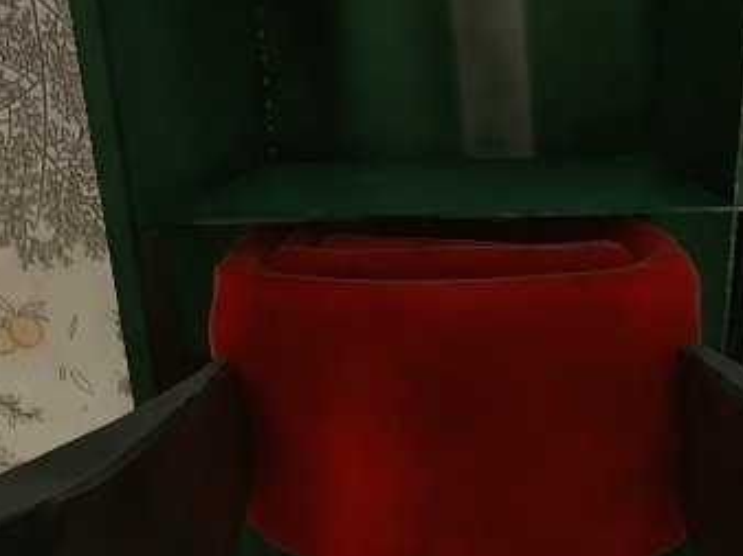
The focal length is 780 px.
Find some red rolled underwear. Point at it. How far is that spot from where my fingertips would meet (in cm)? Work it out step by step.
Where the fingertips would meet: at (456, 335), depth: about 14.5 cm
Red rolled underwear: at (546, 407), depth: about 13.0 cm
Ahead = object depth - fingertip depth = 13.0 - 14.5 = -1.5 cm
Right of the fingertips: about 1.5 cm
Down from the fingertips: about 1.1 cm
Distance = sqrt(ahead^2 + right^2 + down^2) = sqrt((-1.5)^2 + 1.5^2 + 1.1^2) = 2.4 cm
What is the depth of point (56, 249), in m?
0.225
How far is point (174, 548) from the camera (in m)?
0.108
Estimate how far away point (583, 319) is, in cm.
12.7
